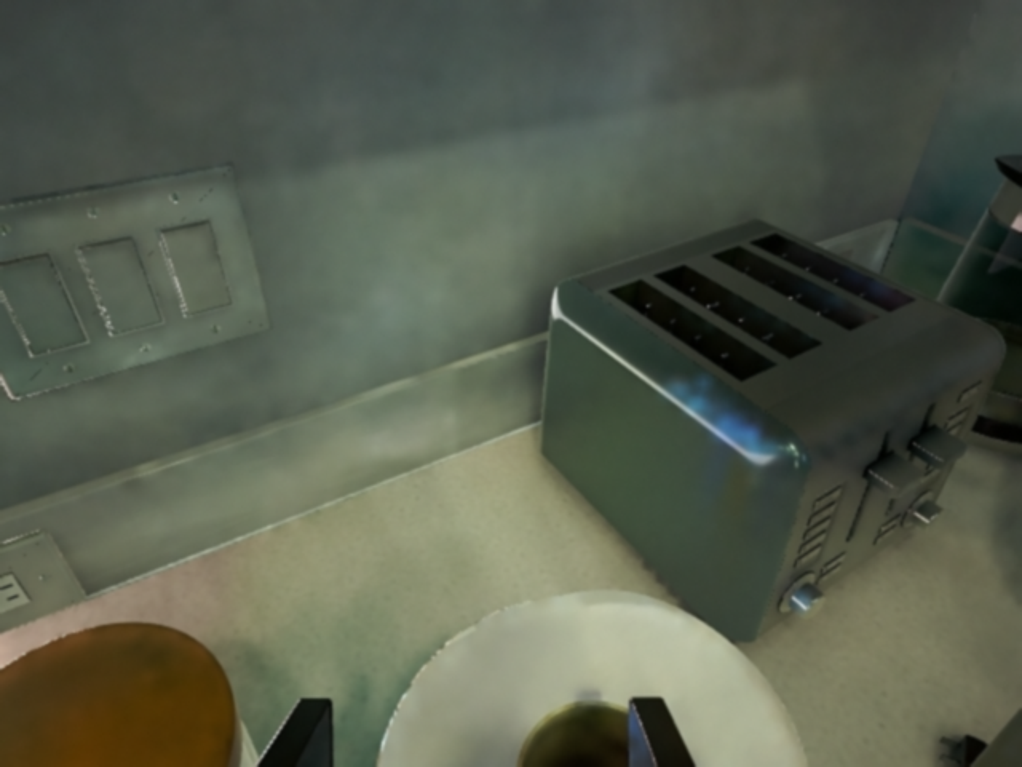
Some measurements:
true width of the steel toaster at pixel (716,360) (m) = 0.344
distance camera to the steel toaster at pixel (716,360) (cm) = 51.3
